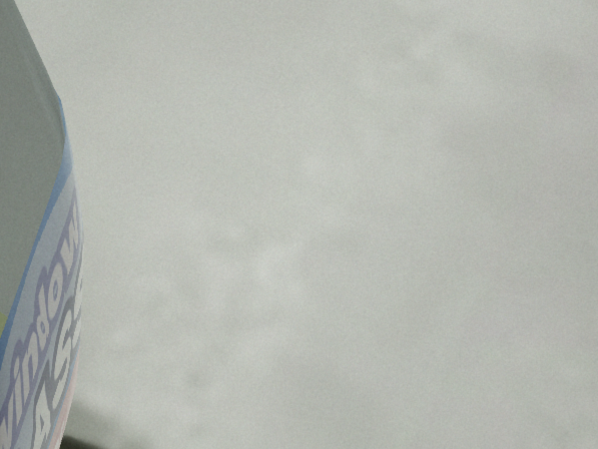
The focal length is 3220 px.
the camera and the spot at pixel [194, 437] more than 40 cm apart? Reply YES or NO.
YES.
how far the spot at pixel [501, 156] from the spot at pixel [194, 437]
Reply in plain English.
The straight-line distance between the spot at pixel [501, 156] and the spot at pixel [194, 437] is 8.8 cm.
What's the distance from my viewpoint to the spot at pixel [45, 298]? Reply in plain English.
Seen from the camera, the spot at pixel [45, 298] lies at a depth of 46.0 cm.
